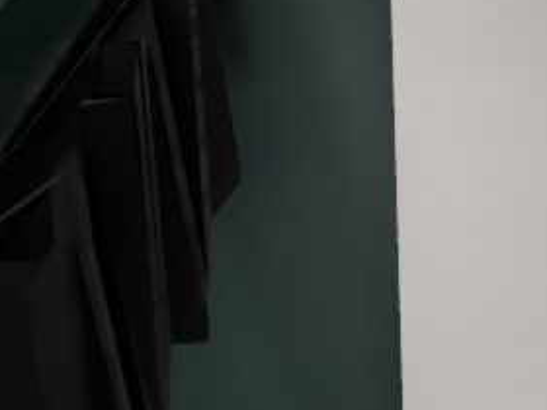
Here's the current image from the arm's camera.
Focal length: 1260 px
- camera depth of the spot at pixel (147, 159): 6 cm.
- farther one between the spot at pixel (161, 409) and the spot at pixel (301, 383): The spot at pixel (301, 383).
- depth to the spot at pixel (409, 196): 10 cm.
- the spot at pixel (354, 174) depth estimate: 10 cm.
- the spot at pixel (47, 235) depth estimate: 5 cm.
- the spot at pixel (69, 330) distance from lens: 5 cm.
